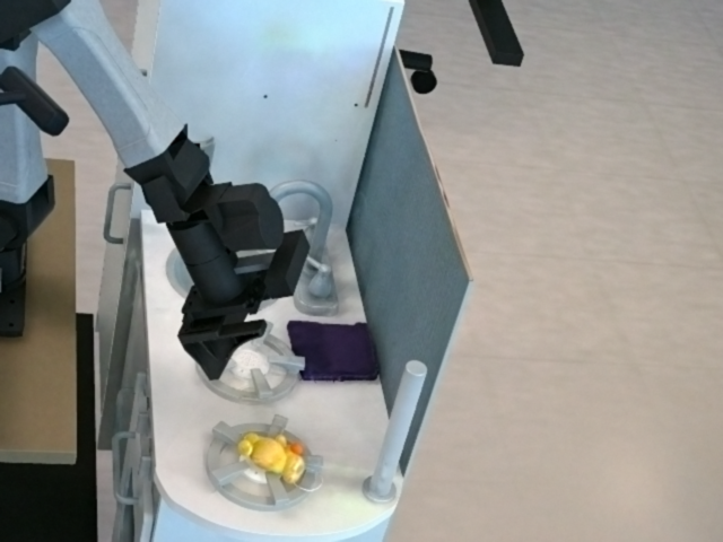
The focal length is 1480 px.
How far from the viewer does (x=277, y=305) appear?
1.985m

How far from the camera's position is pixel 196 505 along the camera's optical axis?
1.692m

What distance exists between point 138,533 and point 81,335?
80.0 centimetres

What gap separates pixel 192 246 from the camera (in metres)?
1.604

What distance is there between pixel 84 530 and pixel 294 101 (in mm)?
753

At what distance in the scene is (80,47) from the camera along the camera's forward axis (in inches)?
59.14

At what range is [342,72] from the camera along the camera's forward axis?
6.490 feet

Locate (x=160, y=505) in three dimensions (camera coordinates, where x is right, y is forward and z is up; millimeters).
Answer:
(-237, 1747, -277)

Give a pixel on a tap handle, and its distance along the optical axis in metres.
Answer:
[322,287], 1.980 metres

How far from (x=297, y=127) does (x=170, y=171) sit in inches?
19.64

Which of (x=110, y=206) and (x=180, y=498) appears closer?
(x=180, y=498)

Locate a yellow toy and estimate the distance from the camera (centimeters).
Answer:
(267, 448), 171.8 centimeters

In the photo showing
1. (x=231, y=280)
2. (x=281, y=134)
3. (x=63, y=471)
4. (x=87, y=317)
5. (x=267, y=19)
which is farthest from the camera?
(x=87, y=317)

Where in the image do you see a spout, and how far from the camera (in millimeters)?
[320, 238], 1989 millimeters

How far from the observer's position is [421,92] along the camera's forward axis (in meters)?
3.416

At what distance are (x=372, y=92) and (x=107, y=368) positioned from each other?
63.7cm

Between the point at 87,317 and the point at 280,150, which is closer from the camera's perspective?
the point at 280,150

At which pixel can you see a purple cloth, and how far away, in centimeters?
[320,343], 193.3 centimeters

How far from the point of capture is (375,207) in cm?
200.5

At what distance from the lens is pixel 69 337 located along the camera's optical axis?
172.1 centimetres

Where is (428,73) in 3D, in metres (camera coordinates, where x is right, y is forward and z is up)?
(0.154, 3.386, 0.451)
